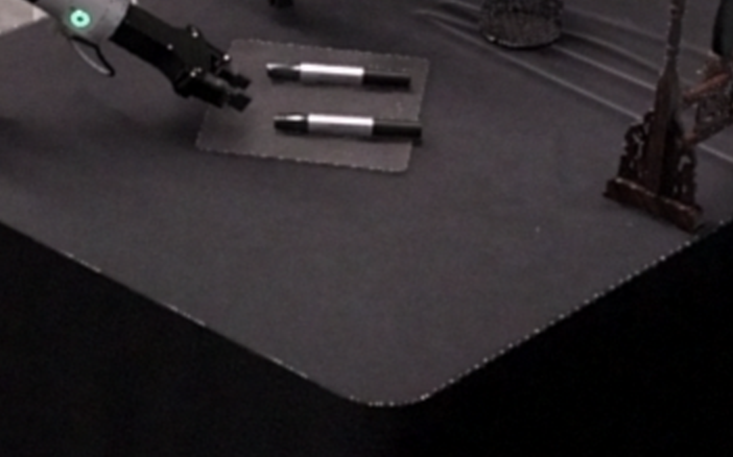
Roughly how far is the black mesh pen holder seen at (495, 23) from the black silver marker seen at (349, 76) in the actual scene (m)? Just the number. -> 0.18
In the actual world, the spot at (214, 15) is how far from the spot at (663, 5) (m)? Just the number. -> 0.46
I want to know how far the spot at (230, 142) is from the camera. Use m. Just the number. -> 3.11
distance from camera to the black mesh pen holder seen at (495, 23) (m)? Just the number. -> 3.31
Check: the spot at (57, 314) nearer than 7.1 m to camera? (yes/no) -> Yes.
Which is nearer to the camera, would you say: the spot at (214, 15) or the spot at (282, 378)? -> spot at (282, 378)
